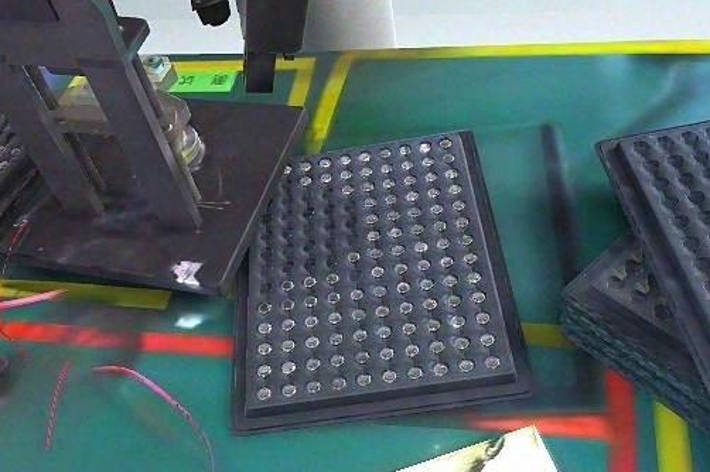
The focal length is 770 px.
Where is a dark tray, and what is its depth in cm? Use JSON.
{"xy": [355, 334], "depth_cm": 57.4}
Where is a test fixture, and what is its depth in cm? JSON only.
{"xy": [167, 187], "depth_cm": 61.2}
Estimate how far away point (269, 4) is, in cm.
53.1
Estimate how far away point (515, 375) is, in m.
0.54
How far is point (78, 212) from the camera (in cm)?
68.0
